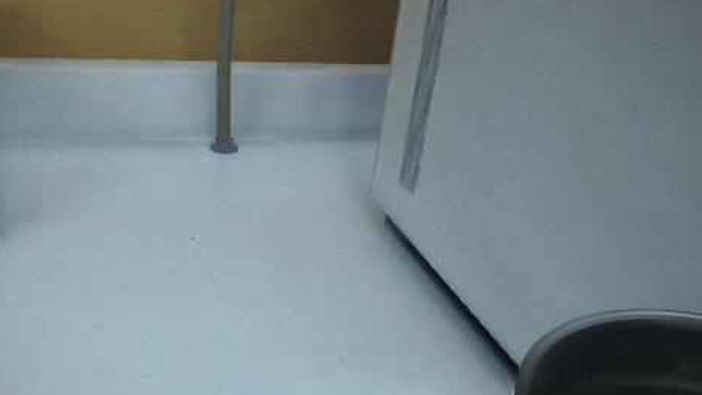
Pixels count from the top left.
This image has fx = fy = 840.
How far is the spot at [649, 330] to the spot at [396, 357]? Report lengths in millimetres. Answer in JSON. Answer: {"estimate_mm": 206}
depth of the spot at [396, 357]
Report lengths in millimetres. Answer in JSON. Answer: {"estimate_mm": 360}
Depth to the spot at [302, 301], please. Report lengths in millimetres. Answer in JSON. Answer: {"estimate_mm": 392}
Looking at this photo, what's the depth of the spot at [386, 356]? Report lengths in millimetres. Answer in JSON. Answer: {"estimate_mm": 361}
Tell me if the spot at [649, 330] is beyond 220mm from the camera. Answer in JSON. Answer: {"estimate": false}
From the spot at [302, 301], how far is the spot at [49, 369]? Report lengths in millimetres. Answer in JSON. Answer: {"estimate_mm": 120}
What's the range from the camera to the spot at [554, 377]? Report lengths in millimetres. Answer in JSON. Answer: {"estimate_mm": 155}
